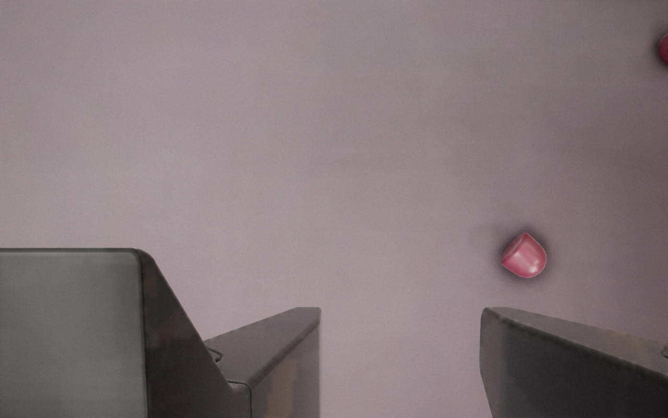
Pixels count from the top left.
The range from the camera to the pink candy at 525,255 is 8.3 in.
A grasp on the pink candy at 525,255 requires a jaw opening of about 0.5 in.
